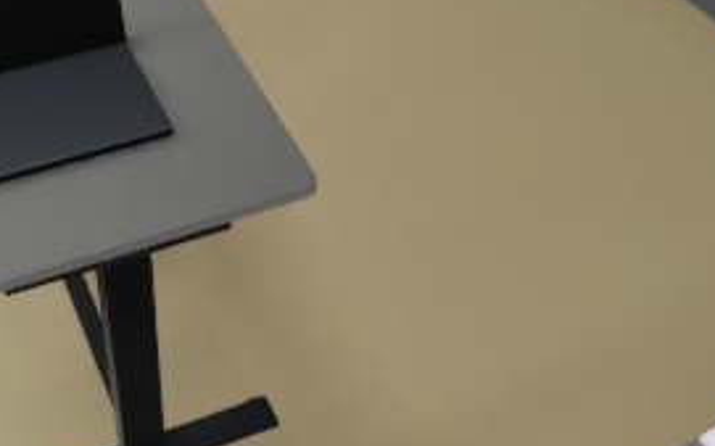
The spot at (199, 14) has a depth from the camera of 206 centimeters.
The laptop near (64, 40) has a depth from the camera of 191 centimeters.
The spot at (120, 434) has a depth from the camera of 211 centimeters.
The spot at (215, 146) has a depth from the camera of 183 centimeters.
